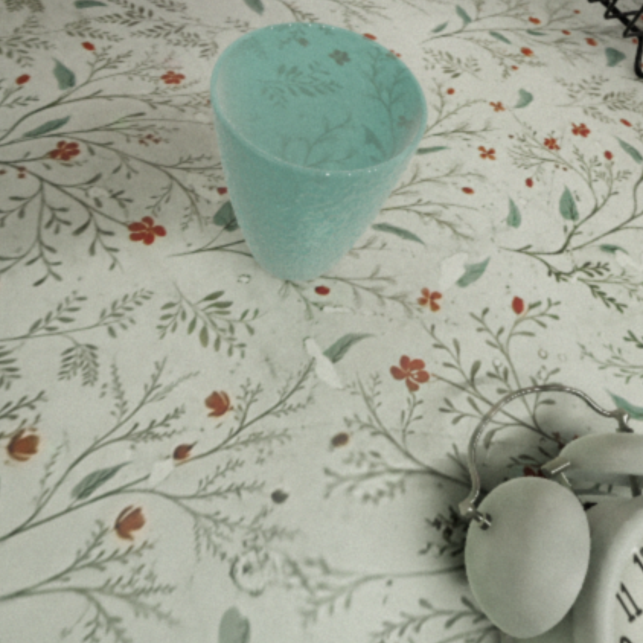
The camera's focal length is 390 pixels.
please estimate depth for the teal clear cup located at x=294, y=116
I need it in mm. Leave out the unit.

178

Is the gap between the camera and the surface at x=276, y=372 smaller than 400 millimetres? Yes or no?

yes

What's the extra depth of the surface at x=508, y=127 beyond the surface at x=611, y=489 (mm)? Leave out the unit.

86

